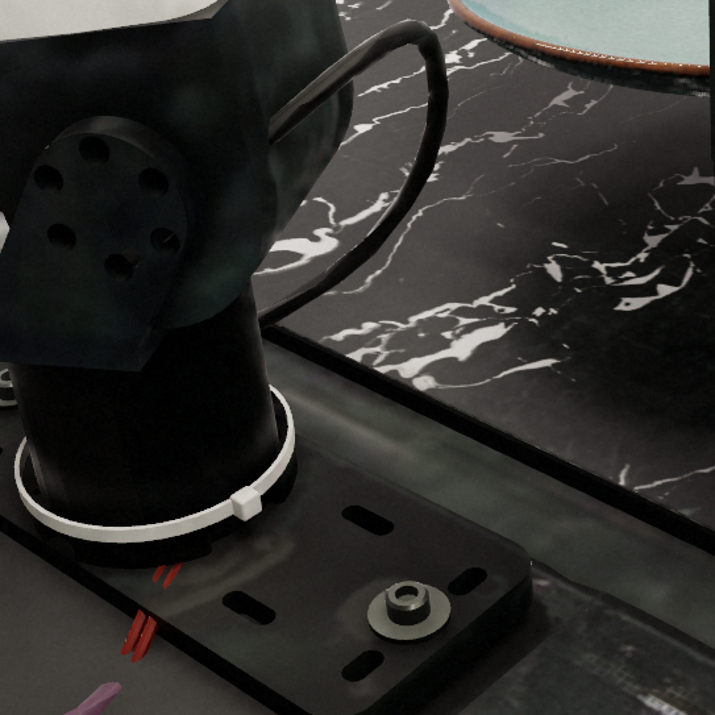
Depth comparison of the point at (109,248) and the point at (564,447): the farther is the point at (564,447).
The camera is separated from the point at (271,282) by 550 millimeters.
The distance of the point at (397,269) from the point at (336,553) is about 159 millimeters.
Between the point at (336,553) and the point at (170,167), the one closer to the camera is the point at (170,167).
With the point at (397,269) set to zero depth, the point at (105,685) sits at -157 millimeters.
